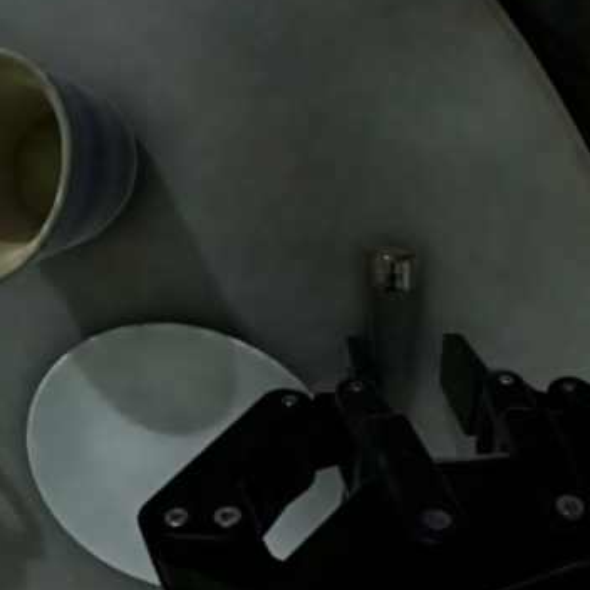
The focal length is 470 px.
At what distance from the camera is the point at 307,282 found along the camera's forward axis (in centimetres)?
17.5

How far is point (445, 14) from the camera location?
0.494 feet

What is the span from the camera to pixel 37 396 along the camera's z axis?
6.60 inches

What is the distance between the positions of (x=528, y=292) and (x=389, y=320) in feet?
0.21

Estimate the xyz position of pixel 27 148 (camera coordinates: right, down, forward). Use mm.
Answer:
(-99, -57, 150)

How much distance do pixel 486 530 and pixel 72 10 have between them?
0.21 m

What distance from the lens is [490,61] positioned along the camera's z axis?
0.508 ft

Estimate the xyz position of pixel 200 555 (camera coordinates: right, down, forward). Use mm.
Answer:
(-18, 47, 74)

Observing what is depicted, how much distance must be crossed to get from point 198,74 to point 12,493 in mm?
218

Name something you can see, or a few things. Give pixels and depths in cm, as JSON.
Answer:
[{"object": "blue mug", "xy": [56, 151], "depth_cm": 15.1}]

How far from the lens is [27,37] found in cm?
14.8

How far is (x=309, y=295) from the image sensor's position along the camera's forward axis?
0.579ft

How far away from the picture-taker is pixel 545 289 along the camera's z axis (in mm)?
177

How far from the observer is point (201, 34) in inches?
5.97

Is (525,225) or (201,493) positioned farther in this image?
(525,225)

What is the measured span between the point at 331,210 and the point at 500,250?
2.73 inches

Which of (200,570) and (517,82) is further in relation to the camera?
(517,82)
